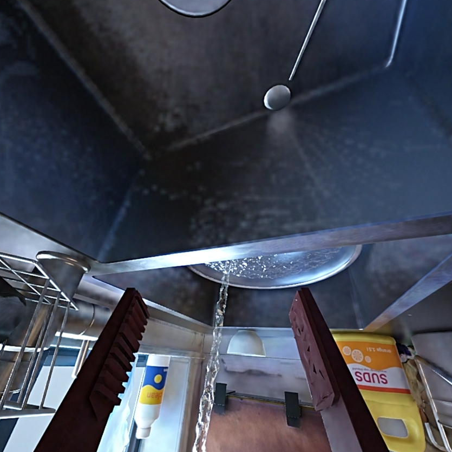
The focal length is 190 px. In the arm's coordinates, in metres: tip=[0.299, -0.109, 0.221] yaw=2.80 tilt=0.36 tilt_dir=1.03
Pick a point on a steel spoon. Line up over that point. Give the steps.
Steel spoon: pixel (277, 100)
Where the gripper would land: (238, 88)
Offset right in the picture: about 0.045 m
Offset up in the picture: about -0.007 m
Picture right, in the arm's axes = (cos(yaw), sin(yaw)) = (cos(2.80), sin(2.80)) = (-0.942, 0.335)
Picture up, in the arm's axes = (-sin(yaw), cos(yaw)) = (-0.335, -0.942)
Move = offset right * picture right + offset up * picture up = 0.045 * (-0.942, 0.335) + (-0.007) * (-0.335, -0.942) = (-0.040, 0.022) m
Target = tip + move = (0.299, -0.109) + (-0.040, 0.022) = (0.259, -0.087) m
Length of the move = sqrt((-0.040)^2 + 0.022^2) = 0.046 m
Lined up before the move (within 0.02 m)? 0.046 >= 0.02, so no
